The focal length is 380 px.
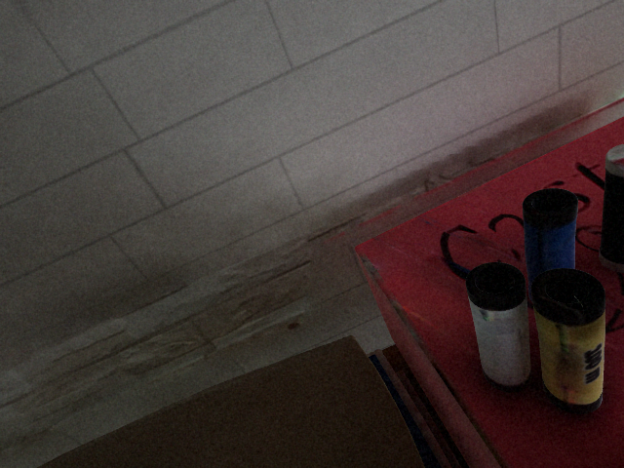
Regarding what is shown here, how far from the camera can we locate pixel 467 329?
18.2 centimetres

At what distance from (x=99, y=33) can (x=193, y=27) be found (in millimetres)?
59

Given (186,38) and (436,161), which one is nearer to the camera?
(186,38)

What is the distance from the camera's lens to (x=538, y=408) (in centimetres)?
14.4

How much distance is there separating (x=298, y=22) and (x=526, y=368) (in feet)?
0.828

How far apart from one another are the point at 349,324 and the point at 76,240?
0.283 meters

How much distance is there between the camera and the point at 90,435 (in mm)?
427

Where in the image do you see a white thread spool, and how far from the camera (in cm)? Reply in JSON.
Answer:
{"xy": [499, 280], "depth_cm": 13.7}

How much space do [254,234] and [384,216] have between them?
12.6 cm

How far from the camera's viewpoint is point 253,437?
0.230 metres

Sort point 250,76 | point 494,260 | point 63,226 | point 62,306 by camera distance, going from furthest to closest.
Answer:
point 62,306 → point 63,226 → point 250,76 → point 494,260

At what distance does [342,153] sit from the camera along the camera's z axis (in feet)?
1.062

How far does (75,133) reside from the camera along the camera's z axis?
27.0 centimetres

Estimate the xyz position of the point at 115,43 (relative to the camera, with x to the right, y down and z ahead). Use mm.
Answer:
(-130, -126, 249)

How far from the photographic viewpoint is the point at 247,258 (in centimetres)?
35.6

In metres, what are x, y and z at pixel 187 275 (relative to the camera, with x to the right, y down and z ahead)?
(-0.116, 0.039, 0.350)

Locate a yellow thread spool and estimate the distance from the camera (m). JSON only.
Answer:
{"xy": [568, 348], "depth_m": 0.120}

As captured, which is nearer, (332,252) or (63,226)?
(63,226)

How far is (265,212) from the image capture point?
335 millimetres
